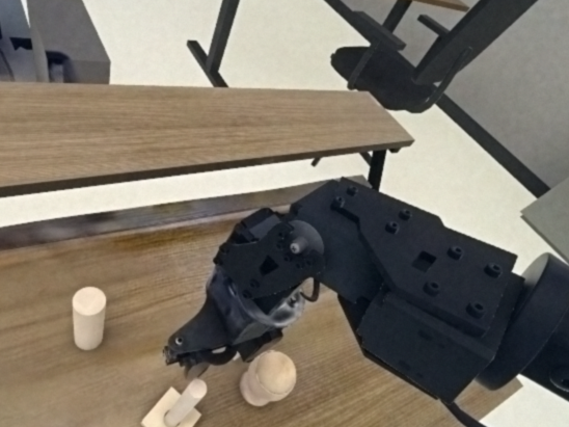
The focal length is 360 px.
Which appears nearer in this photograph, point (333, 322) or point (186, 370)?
point (186, 370)

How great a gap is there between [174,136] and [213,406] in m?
0.315

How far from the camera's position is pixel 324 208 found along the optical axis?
6.04 inches

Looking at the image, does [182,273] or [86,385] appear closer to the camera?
[86,385]

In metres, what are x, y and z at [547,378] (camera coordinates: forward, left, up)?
(0.128, -0.082, -0.053)

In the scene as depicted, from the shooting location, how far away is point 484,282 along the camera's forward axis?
12.6 cm

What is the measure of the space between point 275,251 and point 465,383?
0.081 m

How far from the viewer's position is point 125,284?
0.420 metres

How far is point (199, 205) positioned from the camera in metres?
0.548

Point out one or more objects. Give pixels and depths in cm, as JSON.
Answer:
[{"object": "thin cylinder", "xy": [177, 411], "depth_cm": 30.2}, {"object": "thick cylinder", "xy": [84, 308], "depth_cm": 29.6}, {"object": "egg cup", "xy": [259, 394], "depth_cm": 36.3}]

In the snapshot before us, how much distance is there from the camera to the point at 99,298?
1.009 feet

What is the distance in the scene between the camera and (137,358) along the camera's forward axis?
371 millimetres

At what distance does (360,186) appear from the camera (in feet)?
0.546

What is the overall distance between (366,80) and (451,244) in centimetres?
182.3

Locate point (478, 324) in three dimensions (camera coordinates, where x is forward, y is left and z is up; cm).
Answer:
(11.0, -5.3, -3.1)

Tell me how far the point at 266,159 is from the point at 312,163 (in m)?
1.583

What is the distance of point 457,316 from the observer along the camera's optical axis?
0.364 ft

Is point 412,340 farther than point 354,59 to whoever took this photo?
No
